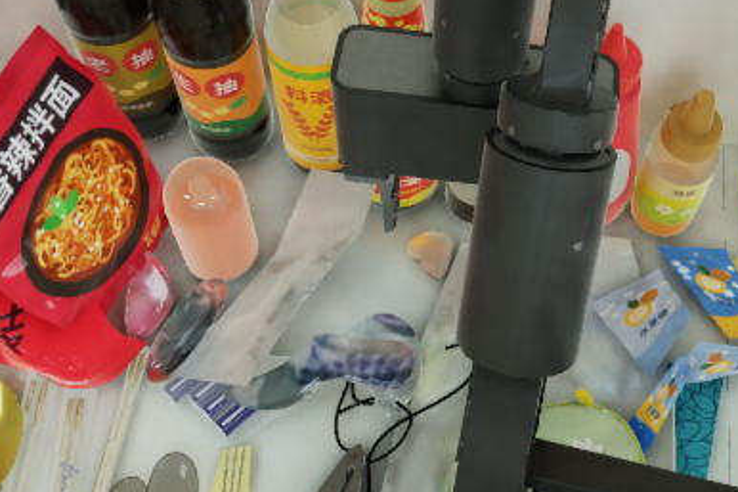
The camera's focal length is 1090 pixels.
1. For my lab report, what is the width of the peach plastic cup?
approx. 49 millimetres
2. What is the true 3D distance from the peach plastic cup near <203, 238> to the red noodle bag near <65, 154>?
approx. 98 millimetres
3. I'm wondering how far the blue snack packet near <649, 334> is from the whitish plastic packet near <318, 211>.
approx. 237 millimetres
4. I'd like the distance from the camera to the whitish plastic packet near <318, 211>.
approx. 739 millimetres
